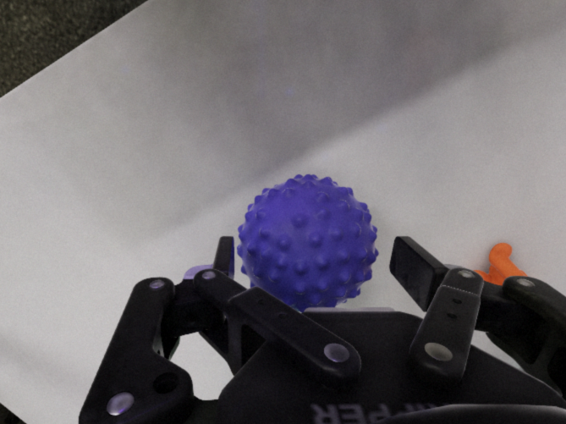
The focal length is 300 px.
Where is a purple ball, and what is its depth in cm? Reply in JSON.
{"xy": [303, 258], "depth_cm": 14.9}
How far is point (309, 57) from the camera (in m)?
0.185
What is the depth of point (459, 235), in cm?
23.6
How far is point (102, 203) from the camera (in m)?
0.220
